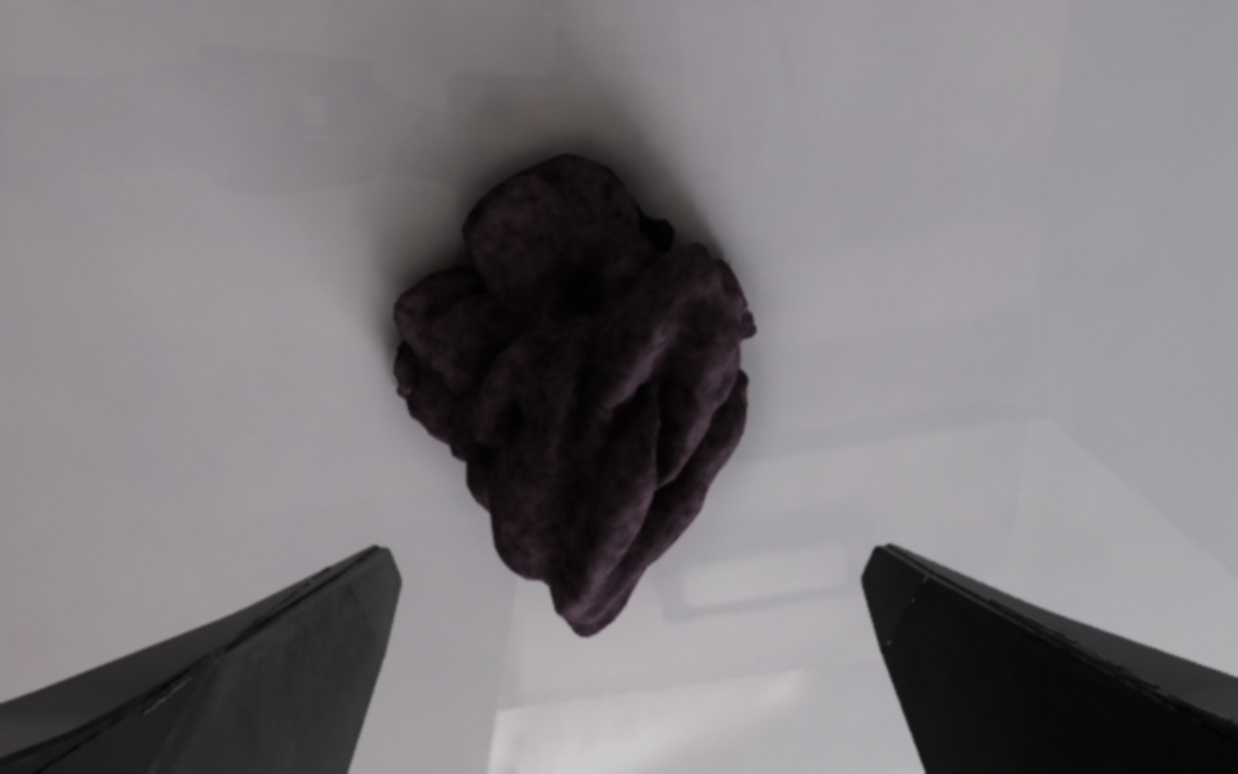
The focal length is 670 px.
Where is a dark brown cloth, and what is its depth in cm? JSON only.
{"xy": [553, 376], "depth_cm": 14.2}
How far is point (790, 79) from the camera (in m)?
0.146
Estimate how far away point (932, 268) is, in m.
0.166
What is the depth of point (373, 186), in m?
0.154
